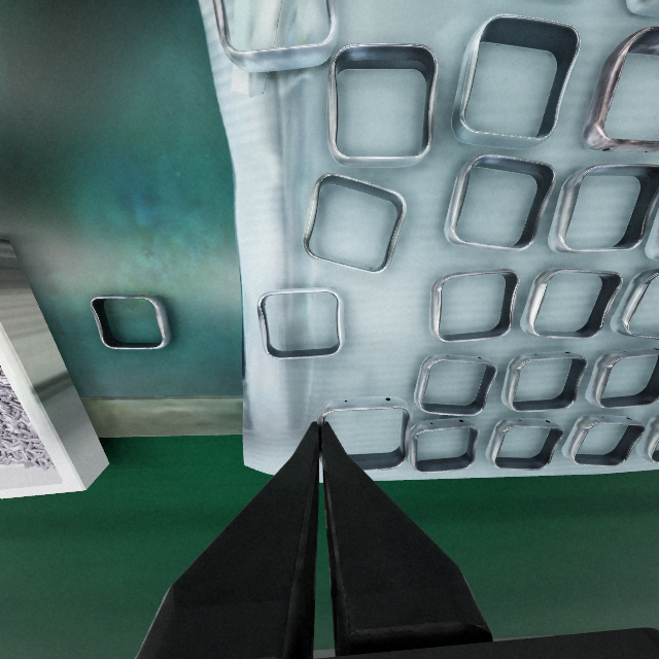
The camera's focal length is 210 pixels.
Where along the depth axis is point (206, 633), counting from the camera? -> Maybe 0.028 m.
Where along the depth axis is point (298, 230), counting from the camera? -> Maybe 0.111 m.
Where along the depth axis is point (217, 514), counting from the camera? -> Maybe 0.231 m.
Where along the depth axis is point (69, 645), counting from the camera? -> Maybe 0.294 m.
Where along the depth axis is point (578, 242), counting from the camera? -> Maybe 0.115 m.
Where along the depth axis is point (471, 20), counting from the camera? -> Maybe 0.087 m.
